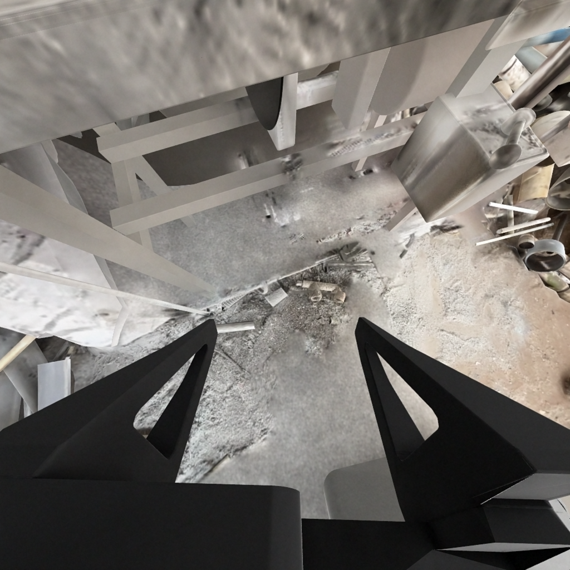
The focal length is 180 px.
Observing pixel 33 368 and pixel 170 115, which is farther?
pixel 33 368

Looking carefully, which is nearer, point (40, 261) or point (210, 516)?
point (210, 516)

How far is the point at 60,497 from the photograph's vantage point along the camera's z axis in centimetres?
3.4

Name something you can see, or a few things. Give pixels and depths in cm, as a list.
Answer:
- grey handle (511, 155): 18.7 cm
- pale yellow stick (8, 357): 53.6 cm

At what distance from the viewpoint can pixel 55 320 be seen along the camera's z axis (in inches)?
17.77

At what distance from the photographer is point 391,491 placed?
1.502 ft

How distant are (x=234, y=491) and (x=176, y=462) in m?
0.071

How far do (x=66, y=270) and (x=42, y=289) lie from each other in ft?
0.183

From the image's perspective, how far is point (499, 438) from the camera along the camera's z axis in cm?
4.0

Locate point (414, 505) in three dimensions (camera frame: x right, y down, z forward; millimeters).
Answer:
(47, 79, 65)

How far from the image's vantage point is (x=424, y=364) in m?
0.064

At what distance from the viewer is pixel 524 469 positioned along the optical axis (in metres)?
0.036

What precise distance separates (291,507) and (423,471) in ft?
0.187

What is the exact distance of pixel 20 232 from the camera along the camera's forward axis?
0.369 meters

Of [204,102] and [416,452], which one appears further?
[204,102]

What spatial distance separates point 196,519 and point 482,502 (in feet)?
0.215

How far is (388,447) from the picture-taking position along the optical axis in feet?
0.263

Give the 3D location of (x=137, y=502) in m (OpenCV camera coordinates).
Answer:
(-0.027, 0.040, 0.033)
